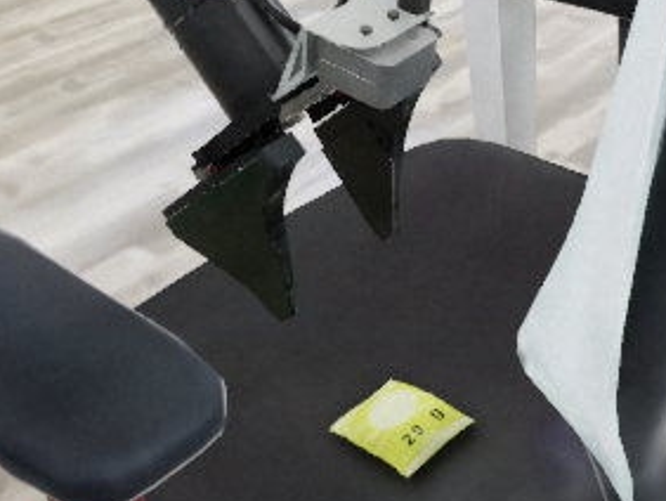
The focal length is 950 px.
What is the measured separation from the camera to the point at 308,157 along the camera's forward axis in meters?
1.881

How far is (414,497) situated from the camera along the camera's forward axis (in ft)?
1.930

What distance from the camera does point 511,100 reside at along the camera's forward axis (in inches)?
37.34

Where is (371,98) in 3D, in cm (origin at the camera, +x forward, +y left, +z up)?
(41.5, -1.7, 6.7)

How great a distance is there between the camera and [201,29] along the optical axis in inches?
18.65

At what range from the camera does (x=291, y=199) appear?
1.755 metres

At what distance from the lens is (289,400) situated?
66.0 centimetres

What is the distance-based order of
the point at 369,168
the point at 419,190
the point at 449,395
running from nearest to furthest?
the point at 369,168 < the point at 449,395 < the point at 419,190

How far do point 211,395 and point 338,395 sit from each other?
0.268 meters

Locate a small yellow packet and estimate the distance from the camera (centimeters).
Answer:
(388, 428), 61.2 centimeters

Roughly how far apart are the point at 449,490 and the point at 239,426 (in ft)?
0.485

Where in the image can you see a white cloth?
(577, 320)

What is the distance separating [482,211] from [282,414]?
0.278 metres

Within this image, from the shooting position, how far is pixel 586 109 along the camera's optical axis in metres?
1.927

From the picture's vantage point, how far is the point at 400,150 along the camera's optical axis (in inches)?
21.29

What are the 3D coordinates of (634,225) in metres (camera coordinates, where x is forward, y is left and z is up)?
(0.195, -0.064, 0.005)

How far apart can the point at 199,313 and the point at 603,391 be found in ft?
1.826

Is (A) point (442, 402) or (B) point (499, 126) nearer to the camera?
(A) point (442, 402)

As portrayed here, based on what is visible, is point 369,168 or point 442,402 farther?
point 442,402
